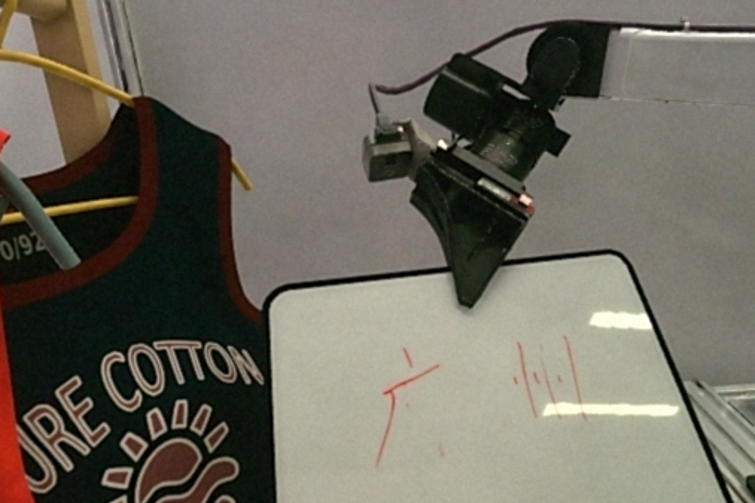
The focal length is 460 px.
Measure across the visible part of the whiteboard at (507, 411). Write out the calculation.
True span: about 30.1 cm
Endpoints: (266, 481), (675, 364)
Span in the image = sqrt((675 - 266)^2 + (481 - 364)^2) = 425 px
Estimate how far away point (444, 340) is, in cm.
33.5
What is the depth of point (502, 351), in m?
0.338
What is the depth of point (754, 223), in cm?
68.8
